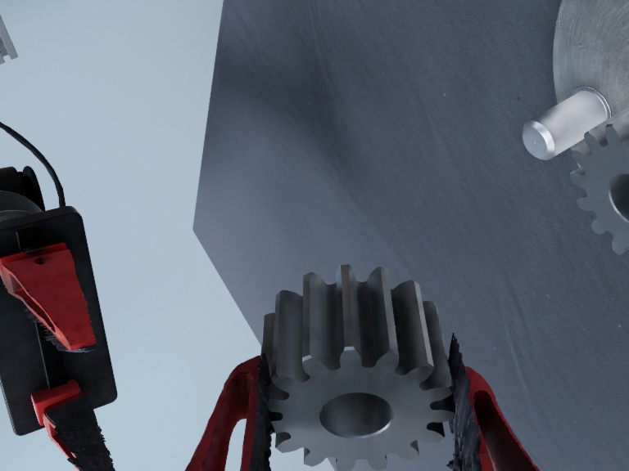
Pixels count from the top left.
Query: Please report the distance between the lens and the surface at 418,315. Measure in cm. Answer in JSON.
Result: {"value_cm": 14.9}
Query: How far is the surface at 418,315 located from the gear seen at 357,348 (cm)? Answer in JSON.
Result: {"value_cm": 1.9}
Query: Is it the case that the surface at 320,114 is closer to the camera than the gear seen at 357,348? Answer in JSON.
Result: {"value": false}
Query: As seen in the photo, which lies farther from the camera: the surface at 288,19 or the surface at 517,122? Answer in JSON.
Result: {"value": "surface at 288,19"}
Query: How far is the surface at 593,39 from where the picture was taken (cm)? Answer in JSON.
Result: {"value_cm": 22.0}
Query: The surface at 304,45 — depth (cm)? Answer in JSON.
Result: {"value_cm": 42.9}
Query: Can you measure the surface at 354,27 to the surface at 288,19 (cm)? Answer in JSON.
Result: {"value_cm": 7.9}
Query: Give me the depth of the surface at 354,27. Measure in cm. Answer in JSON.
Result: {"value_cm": 36.5}
